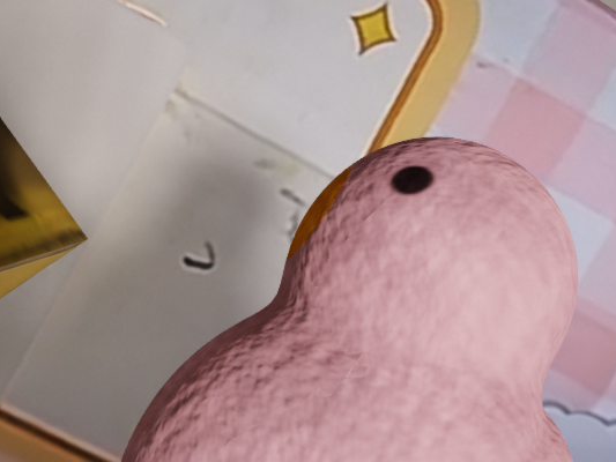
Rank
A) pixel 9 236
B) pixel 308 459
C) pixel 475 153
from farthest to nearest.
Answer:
pixel 9 236 → pixel 475 153 → pixel 308 459

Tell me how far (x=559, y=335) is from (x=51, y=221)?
162mm

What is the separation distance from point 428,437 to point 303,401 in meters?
0.015

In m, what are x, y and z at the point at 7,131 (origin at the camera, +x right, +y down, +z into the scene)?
(-0.095, -0.032, 0.220)

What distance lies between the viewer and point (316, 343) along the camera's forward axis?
89mm

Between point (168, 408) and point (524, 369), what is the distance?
4.8cm

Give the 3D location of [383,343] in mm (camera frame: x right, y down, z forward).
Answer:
(10, 14, 87)

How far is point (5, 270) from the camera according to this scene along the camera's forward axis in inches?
7.02

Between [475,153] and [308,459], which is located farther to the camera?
[475,153]

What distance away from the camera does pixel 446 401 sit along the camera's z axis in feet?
0.270

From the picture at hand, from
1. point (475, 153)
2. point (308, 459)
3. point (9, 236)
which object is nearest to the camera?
point (308, 459)

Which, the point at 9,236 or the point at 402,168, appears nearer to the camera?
the point at 402,168

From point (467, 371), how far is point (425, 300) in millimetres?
10

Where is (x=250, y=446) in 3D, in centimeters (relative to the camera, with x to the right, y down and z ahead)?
(-0.7, 2.5, 8.0)

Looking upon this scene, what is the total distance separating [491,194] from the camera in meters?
0.091

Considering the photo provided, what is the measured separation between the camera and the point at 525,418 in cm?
8.7

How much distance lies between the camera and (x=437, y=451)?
78mm

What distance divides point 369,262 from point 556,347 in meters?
0.030

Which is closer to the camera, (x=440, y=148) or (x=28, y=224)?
(x=440, y=148)

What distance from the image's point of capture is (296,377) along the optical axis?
0.278ft

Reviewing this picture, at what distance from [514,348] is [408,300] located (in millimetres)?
16

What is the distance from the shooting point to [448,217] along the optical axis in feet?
0.289

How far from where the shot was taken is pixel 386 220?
9.0cm
